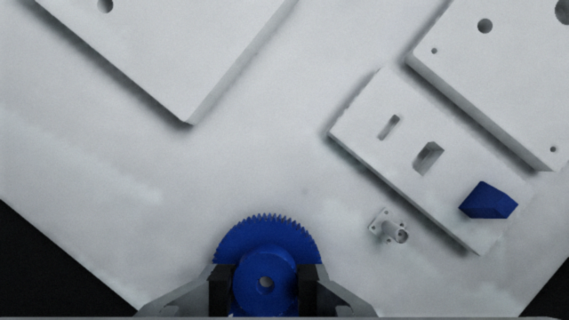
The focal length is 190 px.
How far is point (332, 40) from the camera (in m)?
0.120
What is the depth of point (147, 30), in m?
0.106
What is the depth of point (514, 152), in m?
0.120
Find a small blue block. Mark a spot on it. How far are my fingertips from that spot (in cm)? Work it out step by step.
Where the fingertips would meet: pixel (266, 275), depth ≈ 10.7 cm
Small blue block: pixel (475, 203), depth ≈ 10.6 cm
Forward = object depth - fingertip depth = 10.6 - 10.7 = -0.1 cm
Right of the fingertips ≈ 11.5 cm
Down from the fingertips ≈ -4.0 cm
Straight-line distance = sqrt(forward^2 + right^2 + down^2) = sqrt((-0.1)^2 + 11.5^2 + (-4.0)^2) = 12.2 cm
